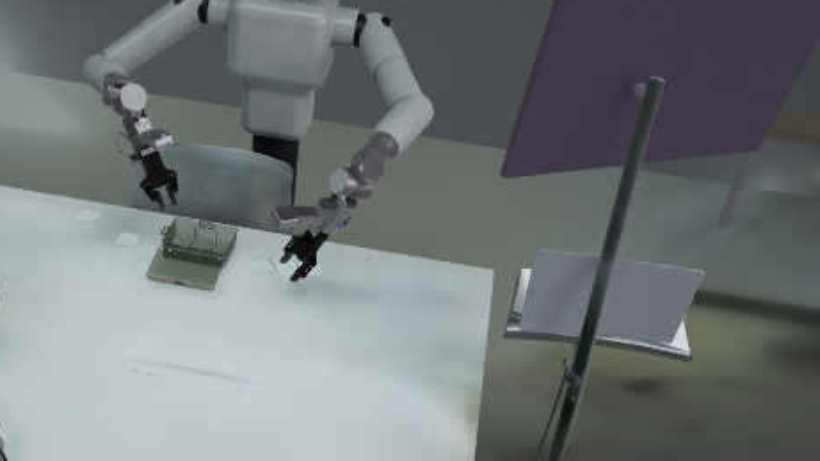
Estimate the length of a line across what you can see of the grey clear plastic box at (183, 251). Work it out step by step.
True size ≈ 17.0 cm
Edges: (158, 246), (227, 260)
Size in the image = √((227 - 158)² + (260 - 246)²) = 70 px
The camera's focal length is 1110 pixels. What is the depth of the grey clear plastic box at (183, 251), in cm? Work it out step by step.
Distance from the camera = focal length × true size / size in the image = 1110 × 17.0 / 70 = 269.6 cm
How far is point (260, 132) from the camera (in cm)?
296.8
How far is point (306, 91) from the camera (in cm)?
286.5
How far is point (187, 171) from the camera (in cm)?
286.3
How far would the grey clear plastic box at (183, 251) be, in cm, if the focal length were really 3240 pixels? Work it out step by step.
Distance from the camera = focal length × true size / size in the image = 3240 × 17.0 / 70 = 786.9 cm
